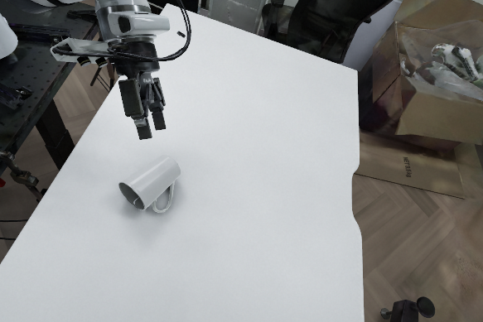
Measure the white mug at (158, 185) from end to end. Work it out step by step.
Real span ≈ 13.7 cm
Edges: (131, 203), (180, 172)
Span in pixels = sqrt((180 - 131)^2 + (203 - 172)^2) = 58 px
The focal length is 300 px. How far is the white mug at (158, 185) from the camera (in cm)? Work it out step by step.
Distance from the camera = focal length * real span / span in pixels = 300 * 13.7 / 58 = 70.9 cm
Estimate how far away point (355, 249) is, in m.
0.82
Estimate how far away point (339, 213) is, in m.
0.87
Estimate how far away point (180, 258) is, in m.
0.69
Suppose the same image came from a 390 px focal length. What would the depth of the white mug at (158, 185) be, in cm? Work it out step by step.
Distance from the camera = focal length * real span / span in pixels = 390 * 13.7 / 58 = 92.1 cm
